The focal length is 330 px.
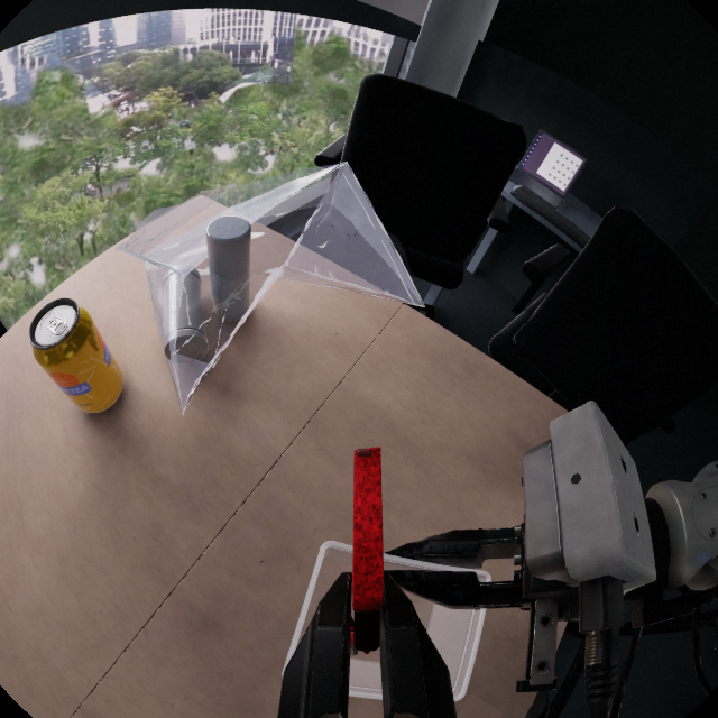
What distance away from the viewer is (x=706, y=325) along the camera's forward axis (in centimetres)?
36.5

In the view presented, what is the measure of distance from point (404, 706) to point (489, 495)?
1.034 feet

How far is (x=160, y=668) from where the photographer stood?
158 millimetres

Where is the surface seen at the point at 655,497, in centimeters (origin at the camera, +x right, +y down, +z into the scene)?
(13.3, 6.2, 9.9)

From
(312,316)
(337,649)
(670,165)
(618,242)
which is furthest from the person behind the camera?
(670,165)

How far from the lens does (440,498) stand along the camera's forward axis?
1.019 feet

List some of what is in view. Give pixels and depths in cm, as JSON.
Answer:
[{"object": "clear plastic bag", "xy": [191, 309], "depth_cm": 29.4}, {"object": "red keychain", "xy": [365, 600], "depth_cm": 7.7}, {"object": "grey cylinder", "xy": [221, 246], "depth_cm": 28.3}, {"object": "yellow drink can", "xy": [90, 374], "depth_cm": 22.7}]

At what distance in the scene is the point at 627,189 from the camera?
110.5cm

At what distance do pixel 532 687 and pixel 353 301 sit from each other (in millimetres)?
424

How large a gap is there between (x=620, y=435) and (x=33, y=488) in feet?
3.32

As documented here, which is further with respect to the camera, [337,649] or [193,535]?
[193,535]

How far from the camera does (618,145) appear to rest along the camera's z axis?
3.320 ft

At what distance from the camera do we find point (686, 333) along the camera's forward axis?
0.41 metres

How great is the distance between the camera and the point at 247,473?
284mm

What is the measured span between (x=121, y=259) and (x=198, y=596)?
0.45m

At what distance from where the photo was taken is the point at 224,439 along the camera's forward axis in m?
0.30

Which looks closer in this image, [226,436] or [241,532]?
[241,532]

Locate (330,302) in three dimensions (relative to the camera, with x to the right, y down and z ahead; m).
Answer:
(-0.037, -0.073, 0.426)
